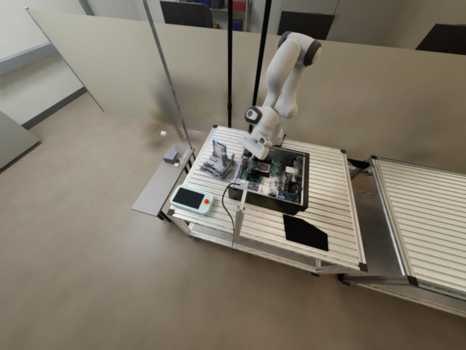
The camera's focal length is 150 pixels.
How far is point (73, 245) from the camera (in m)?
1.478
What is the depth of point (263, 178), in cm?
112.6
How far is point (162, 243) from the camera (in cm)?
149.9
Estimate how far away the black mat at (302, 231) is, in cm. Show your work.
Real size ≈ 25.7 cm
Endpoints: (284, 226), (327, 238)
Size in the image = √((327 − 284)² + (238 − 226)²) = 45 px
Depth = focal length × real size ÷ size in the image = 150 × 25.7 ÷ 45 = 85.7 cm
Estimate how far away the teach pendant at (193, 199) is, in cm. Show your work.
Real size ≈ 27.0 cm
Endpoints: (173, 193), (211, 205)
Size in the image = √((211 − 173)² + (205 − 193)²) = 40 px
Depth = focal length × real size ÷ size in the image = 150 × 27.0 ÷ 40 = 101.2 cm
